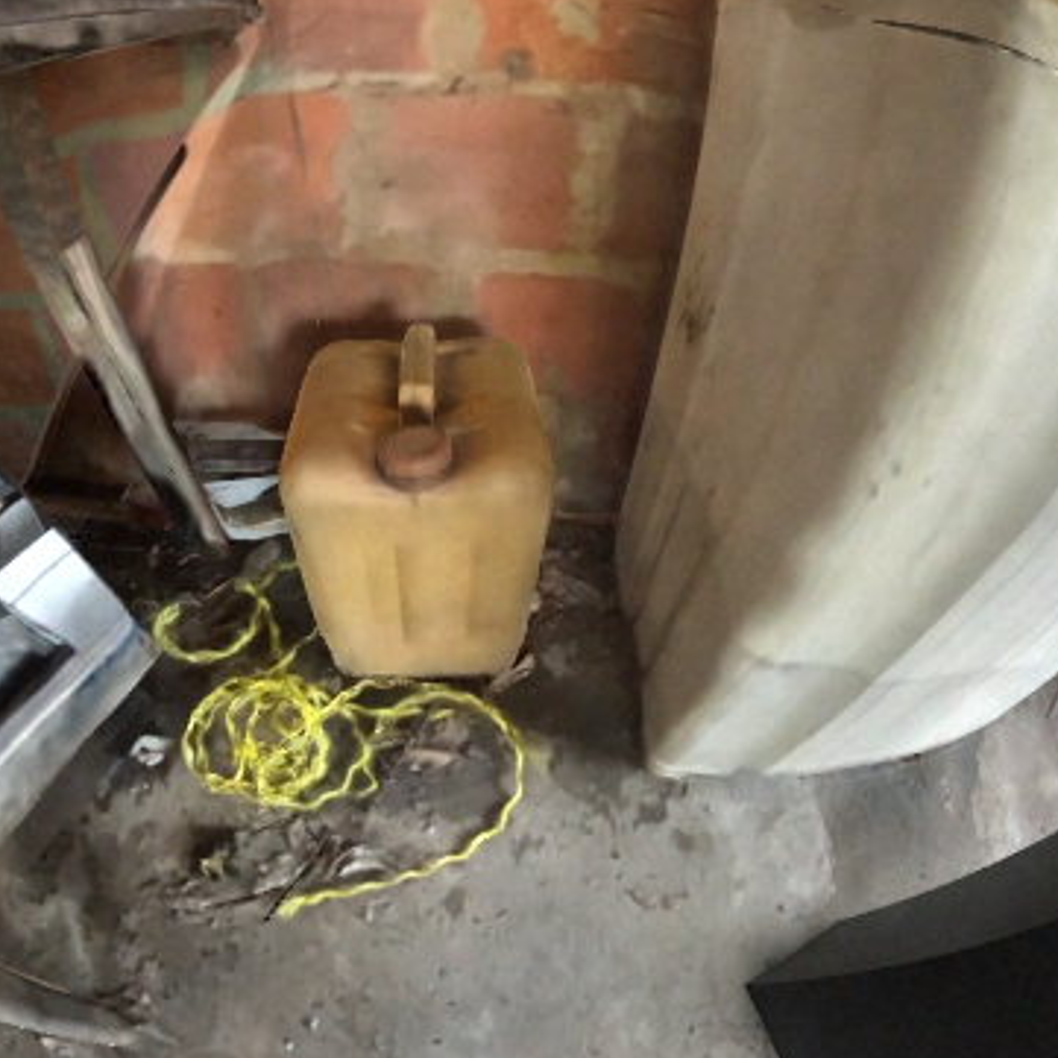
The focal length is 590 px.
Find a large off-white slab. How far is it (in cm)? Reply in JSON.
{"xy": [827, 584], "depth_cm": 31.7}
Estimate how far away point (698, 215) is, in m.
0.482
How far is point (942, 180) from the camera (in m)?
0.181
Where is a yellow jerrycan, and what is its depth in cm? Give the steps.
Position in the image: (470, 572)
Edges: (281, 499), (553, 499)
Size in the image = 553 − 281 = 272 px
True size ≈ 22.6 cm
Distance from the camera = focal length × true size / size in the image = 590 × 22.6 / 272 = 49.0 cm
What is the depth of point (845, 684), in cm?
36.9
